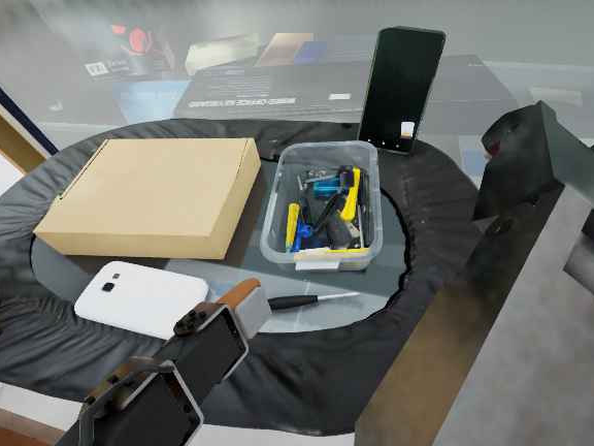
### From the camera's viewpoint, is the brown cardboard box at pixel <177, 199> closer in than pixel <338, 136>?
Yep.

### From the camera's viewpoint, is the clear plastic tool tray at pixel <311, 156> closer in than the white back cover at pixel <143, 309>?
Nope.

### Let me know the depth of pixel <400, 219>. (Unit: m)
Approx. 0.359 metres.

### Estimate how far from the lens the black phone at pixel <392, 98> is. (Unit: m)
Approx. 0.399 metres.

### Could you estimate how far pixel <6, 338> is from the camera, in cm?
Approx. 33.6 centimetres.

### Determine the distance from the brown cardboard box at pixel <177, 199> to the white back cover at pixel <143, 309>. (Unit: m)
Approx. 0.117 metres.

